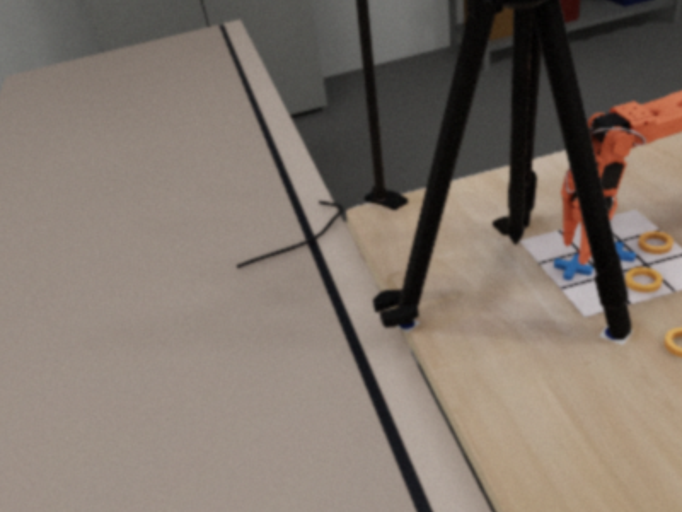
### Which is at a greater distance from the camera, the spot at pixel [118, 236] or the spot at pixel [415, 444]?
the spot at pixel [118, 236]

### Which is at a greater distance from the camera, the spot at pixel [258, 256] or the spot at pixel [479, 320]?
the spot at pixel [258, 256]

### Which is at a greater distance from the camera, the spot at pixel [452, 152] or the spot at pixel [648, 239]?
the spot at pixel [648, 239]

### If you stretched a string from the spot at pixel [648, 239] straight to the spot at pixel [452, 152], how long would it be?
365 mm

